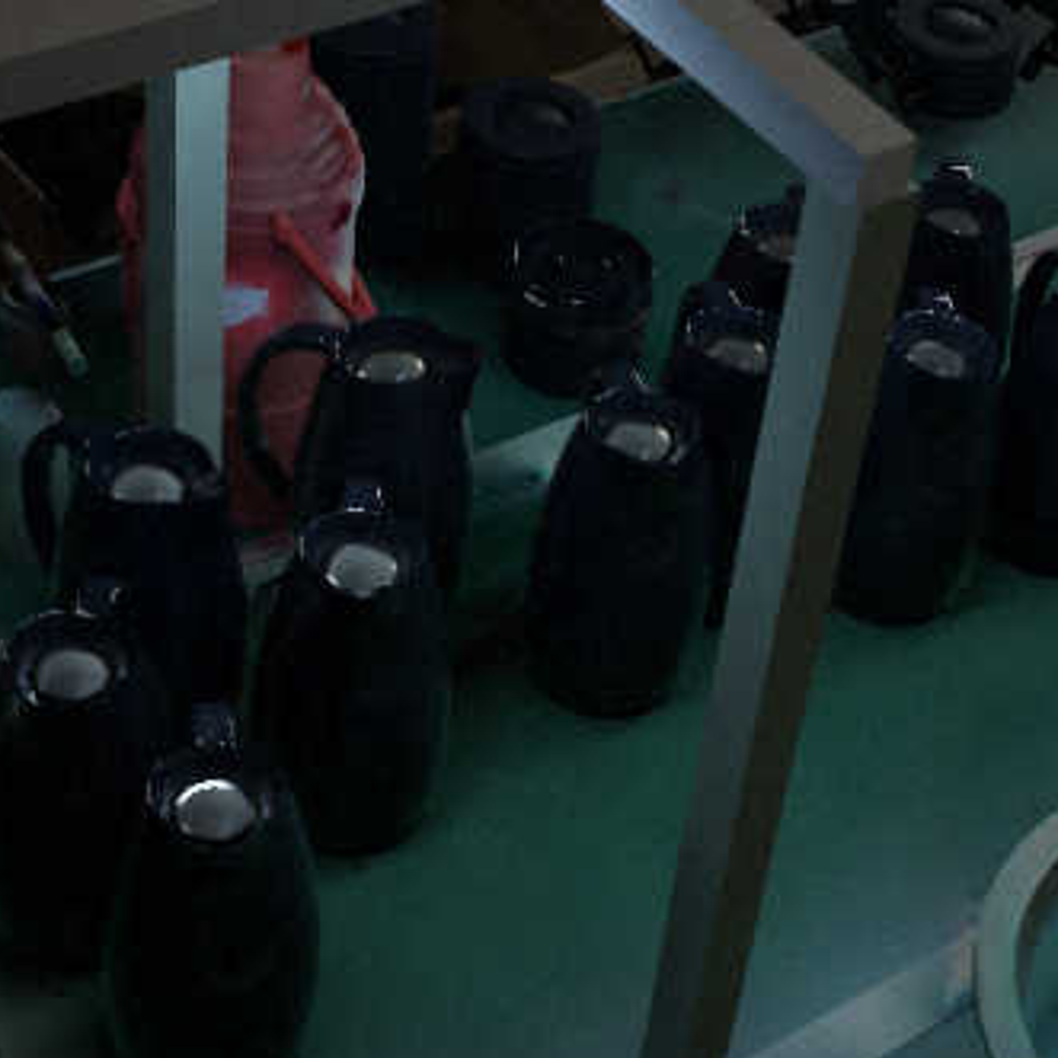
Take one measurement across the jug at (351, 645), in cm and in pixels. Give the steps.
Physical size: about 25.0 cm
Edge pixels: (351, 477), (351, 855)
Size in pixels = 855 - 477 = 378 px
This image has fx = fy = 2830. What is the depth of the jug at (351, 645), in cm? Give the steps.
Depth = focal length * physical size / size in pixels = 2830 * 25.0 / 378 = 187.2 cm
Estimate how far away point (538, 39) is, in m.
2.748
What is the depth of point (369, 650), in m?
1.706
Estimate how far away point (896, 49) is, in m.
2.345
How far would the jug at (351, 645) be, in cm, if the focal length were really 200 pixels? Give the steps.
Depth = focal length * physical size / size in pixels = 200 * 25.0 / 378 = 13.2 cm
